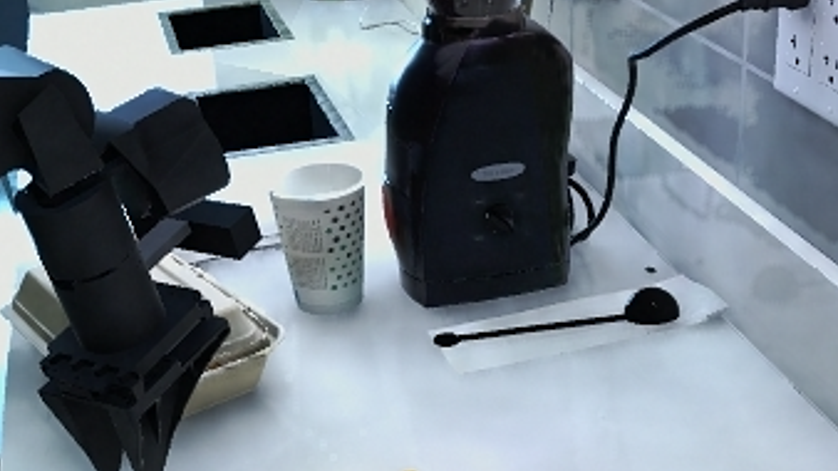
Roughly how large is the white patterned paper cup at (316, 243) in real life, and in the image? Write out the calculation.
True span ≈ 13.5 cm
Edges: (316, 161), (316, 314)
Apparent span = 314 − 161 = 153 px
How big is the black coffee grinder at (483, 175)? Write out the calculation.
True span ≈ 24.1 cm
Edges: (475, 17), (490, 299)
Apparent span = √((490 − 475)² + (299 − 17)²) = 282 px
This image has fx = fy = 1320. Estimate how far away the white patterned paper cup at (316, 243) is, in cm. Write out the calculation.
Depth = focal length × true span / apparent span = 1320 × 13.5 / 153 = 116.5 cm
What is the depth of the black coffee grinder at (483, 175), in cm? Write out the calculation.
Depth = focal length × true span / apparent span = 1320 × 24.1 / 282 = 112.8 cm
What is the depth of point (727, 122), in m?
1.061
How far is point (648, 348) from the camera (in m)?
1.060
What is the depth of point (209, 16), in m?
2.186
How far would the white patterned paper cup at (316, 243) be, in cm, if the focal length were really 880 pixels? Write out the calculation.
Depth = focal length × true span / apparent span = 880 × 13.5 / 153 = 77.6 cm
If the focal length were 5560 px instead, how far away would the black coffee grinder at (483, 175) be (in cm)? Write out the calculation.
Depth = focal length × true span / apparent span = 5560 × 24.1 / 282 = 475.2 cm
